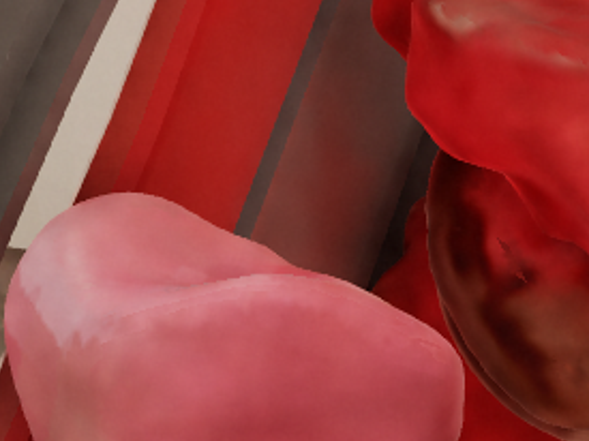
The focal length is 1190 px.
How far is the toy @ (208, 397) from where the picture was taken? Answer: 7.7 cm
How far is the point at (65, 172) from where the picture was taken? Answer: 84.7 cm
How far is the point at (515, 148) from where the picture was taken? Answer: 11.1 cm
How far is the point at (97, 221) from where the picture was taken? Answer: 8.8 cm
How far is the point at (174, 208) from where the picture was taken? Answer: 9.4 cm
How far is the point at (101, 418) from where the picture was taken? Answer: 8.0 cm
